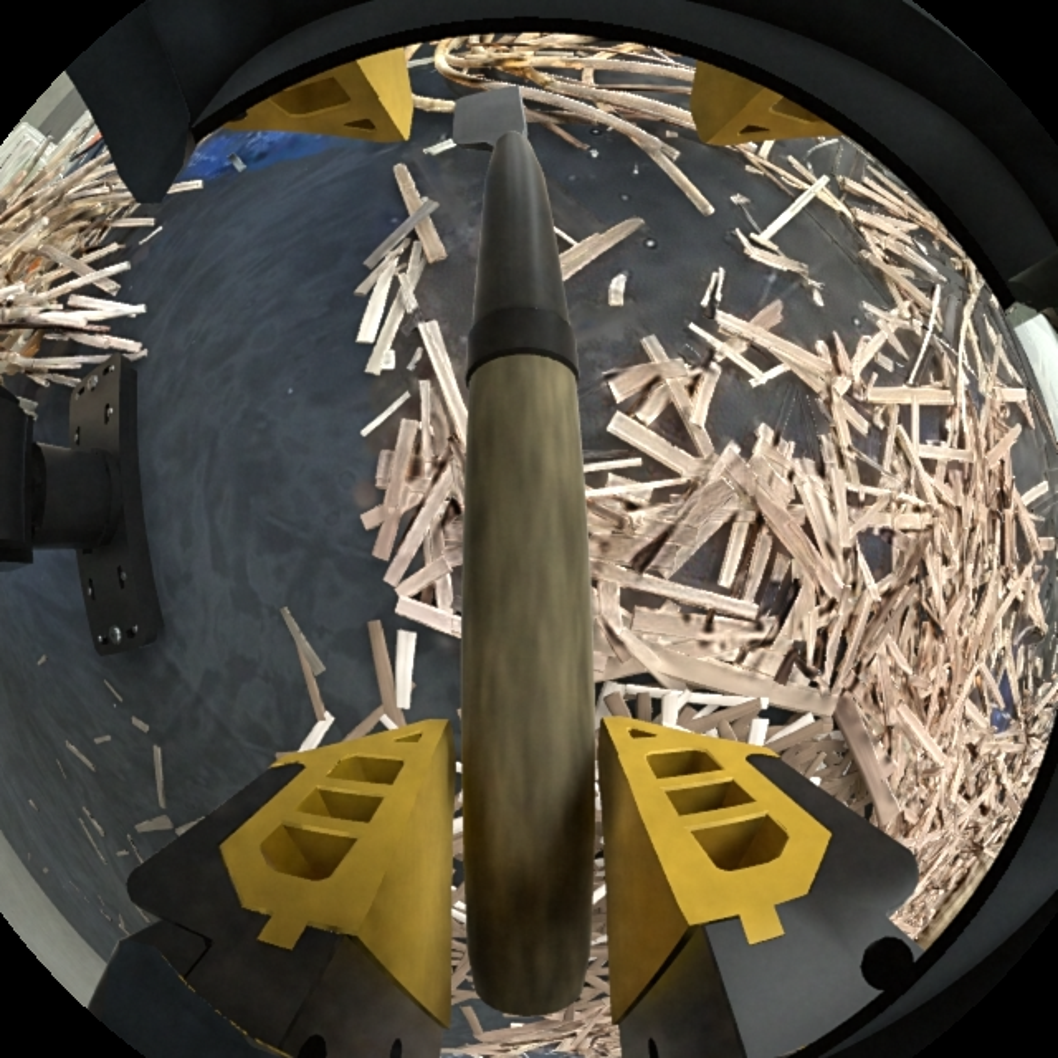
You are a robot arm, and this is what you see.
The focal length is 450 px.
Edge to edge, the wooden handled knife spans 2.5 cm.
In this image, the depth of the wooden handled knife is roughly 8.3 cm.
